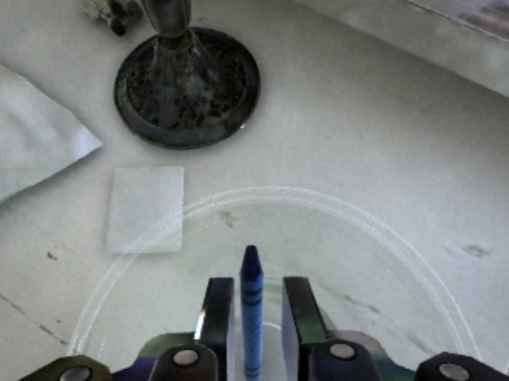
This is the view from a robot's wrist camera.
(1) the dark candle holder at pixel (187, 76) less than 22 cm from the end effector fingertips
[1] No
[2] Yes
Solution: 2
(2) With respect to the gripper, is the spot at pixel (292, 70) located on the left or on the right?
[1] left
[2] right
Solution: 2
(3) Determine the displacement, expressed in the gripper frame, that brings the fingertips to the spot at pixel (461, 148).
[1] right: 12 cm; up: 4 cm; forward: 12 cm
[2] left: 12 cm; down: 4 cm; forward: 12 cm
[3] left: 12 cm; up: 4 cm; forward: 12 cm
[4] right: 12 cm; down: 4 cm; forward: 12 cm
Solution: 1
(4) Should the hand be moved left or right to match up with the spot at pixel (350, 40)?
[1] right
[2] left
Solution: 1
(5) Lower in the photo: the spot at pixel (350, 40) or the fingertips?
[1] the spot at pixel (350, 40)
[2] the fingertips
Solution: 2
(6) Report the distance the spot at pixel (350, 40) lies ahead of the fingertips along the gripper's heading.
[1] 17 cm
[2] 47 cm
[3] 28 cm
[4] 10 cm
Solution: 1
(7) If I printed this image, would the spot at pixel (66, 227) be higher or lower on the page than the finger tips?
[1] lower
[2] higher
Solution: 2
